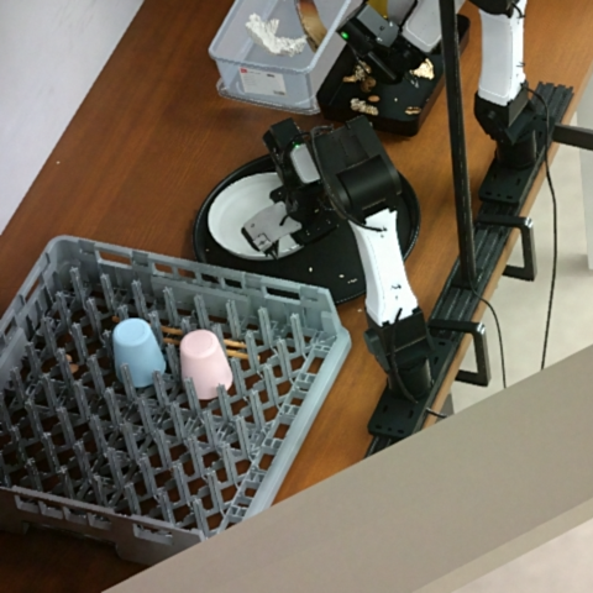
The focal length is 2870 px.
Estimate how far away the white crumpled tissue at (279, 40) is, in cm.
476.8
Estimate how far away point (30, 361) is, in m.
4.349
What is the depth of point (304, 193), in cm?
430.2
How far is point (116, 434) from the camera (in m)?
4.298
